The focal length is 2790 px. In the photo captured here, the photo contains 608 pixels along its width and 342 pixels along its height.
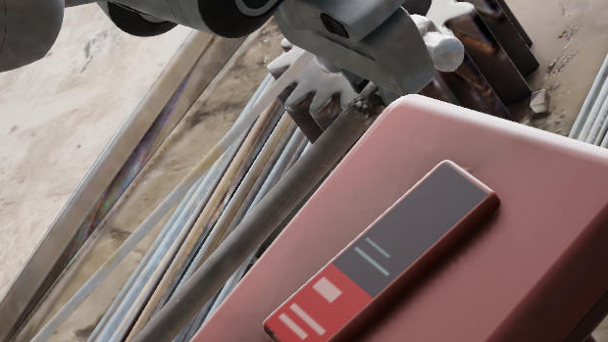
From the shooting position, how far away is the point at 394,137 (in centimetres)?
200.1

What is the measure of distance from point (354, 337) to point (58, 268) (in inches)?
48.74

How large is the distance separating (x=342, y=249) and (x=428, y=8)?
97.9 centimetres

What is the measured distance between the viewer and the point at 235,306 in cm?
196.2

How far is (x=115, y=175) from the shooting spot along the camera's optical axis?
3.076m

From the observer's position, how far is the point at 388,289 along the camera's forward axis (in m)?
1.864

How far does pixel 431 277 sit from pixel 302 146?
109.7cm

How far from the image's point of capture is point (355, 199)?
197.4 centimetres

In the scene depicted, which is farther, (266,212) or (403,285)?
(266,212)

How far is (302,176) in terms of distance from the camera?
2541 millimetres

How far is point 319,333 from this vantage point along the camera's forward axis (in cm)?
187.1

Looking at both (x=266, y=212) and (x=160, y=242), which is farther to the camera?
(x=160, y=242)

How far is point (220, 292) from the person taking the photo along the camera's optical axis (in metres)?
2.860

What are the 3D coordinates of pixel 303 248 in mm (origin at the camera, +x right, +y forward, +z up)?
(0, 1966, -55)

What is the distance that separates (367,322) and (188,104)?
131.9 centimetres

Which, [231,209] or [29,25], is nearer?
[29,25]

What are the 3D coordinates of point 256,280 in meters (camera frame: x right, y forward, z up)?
(-0.034, 1.970, -0.078)

